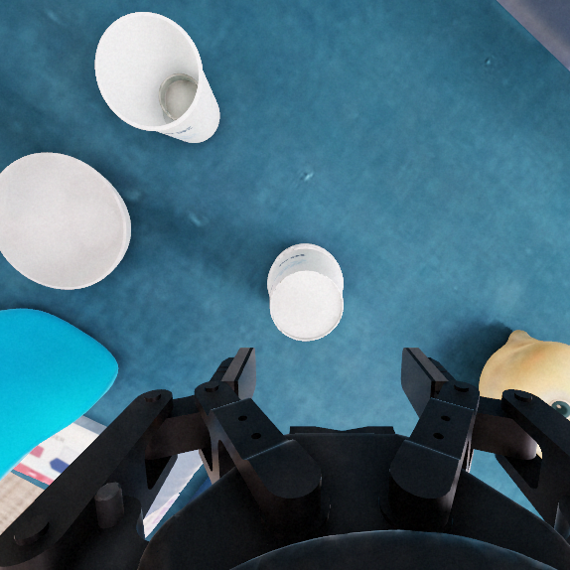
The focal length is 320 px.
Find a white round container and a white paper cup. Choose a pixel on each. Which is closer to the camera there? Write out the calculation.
White round container: pixel (50, 227), depth ≈ 30.8 cm
White paper cup: pixel (133, 84), depth ≈ 25.6 cm
Comparison: 25.6 < 30.8
Closer to the camera: white paper cup
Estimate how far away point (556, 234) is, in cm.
33.6
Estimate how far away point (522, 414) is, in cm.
9.8
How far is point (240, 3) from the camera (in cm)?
28.9
